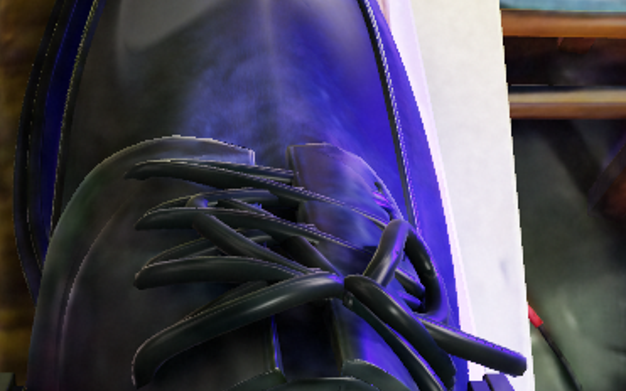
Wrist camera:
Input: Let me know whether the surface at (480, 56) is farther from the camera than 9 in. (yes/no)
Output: Yes
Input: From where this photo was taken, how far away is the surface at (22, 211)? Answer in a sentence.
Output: The depth is 10.7 in.
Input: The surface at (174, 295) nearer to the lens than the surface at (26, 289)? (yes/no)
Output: Yes
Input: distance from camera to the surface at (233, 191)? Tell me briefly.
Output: About 6.0 in.
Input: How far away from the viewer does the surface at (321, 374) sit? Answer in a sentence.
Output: It's about 4.6 in away.
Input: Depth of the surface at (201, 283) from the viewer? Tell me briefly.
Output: Maybe 5.2 in.
